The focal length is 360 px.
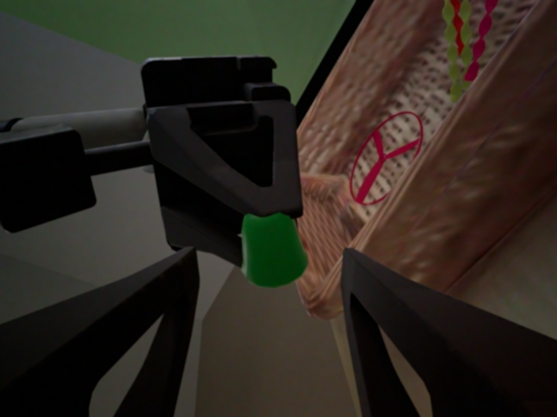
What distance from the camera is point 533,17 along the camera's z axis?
0.618 ft

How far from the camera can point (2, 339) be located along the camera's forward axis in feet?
0.158

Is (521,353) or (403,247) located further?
(403,247)

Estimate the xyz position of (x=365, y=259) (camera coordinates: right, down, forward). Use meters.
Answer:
(0.022, 0.013, 0.093)

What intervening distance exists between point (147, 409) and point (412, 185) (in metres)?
0.193

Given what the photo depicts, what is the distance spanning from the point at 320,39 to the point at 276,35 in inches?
3.49

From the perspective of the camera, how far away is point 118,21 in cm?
69.5

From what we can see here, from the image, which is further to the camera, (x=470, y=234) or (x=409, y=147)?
(x=409, y=147)

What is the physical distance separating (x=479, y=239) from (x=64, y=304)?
27.6cm

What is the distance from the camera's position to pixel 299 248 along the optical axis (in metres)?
0.116

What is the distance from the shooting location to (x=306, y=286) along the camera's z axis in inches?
11.78

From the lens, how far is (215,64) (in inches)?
6.92

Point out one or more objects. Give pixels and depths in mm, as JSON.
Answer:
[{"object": "pink propeller ring", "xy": [401, 150], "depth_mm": 415}]

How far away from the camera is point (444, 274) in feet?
0.925

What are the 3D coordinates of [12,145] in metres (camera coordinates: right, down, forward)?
(-0.113, -0.027, 0.153)

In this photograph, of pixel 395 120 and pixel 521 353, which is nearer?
pixel 521 353

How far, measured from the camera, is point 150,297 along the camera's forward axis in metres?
0.074

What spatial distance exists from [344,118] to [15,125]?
1.223 ft
